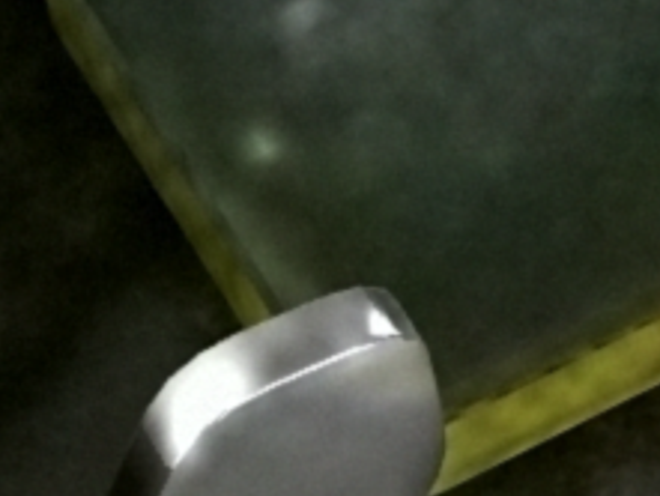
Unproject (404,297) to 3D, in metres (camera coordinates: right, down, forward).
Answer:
(0.007, 0.005, 0.641)

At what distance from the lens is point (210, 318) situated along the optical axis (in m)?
0.664

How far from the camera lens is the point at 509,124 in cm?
65.1

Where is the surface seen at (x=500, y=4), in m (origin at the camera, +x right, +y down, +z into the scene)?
(0.016, -0.023, 0.658)

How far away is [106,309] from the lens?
66.6cm

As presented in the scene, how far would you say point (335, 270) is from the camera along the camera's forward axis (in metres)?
0.643

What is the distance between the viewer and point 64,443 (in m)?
0.658

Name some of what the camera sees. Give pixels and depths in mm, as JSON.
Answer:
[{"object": "faucet lever", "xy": [276, 440], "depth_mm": 537}]

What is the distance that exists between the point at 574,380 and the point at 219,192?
0.038 metres

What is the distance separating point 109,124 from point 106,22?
0.019 metres

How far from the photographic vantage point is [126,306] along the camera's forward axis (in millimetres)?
666

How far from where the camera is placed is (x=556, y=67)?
0.654m

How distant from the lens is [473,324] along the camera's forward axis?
63.9 centimetres
